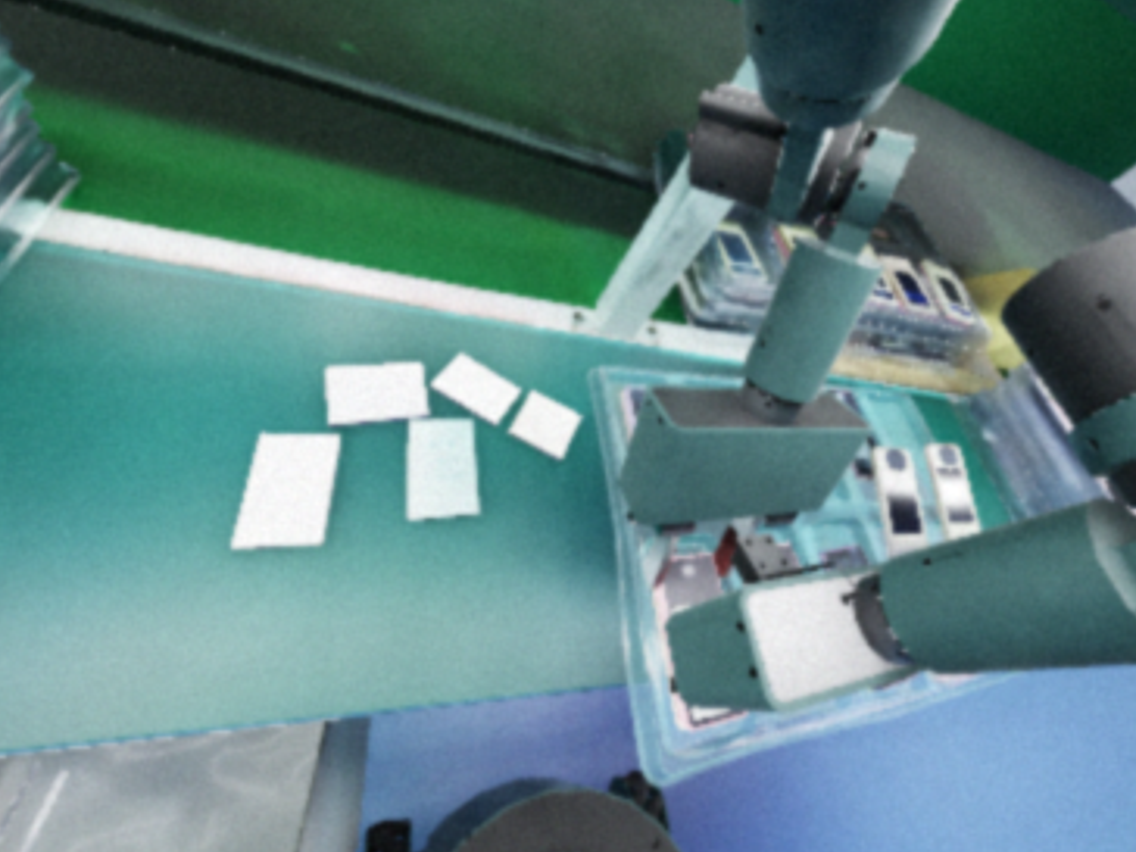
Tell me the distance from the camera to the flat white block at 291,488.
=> 32.2cm
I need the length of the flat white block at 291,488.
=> 7.3cm
